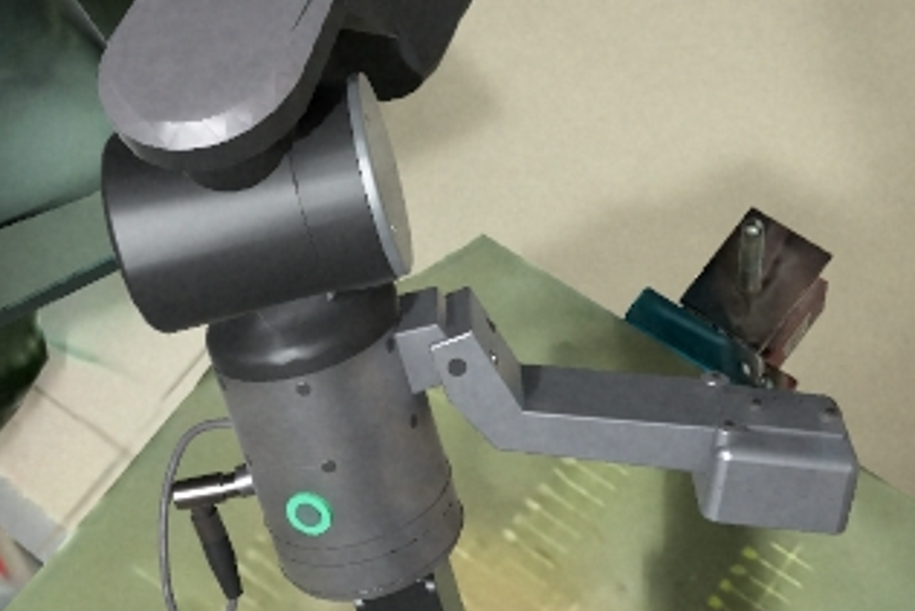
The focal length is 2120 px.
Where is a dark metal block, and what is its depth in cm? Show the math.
Location: (748, 282)
Edge pixels: (715, 253), (815, 320)
Span in pixels = sqrt((815 - 715)^2 + (320 - 253)^2) = 120 px
Actual span: about 6.5 cm
Distance from the camera = focal length * actual span / span in pixels = 2120 * 6.5 / 120 = 114.8 cm
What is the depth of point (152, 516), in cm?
104.6
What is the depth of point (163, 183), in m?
0.568
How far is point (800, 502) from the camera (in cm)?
60.7
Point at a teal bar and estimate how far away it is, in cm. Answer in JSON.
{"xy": [731, 357], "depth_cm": 105.3}
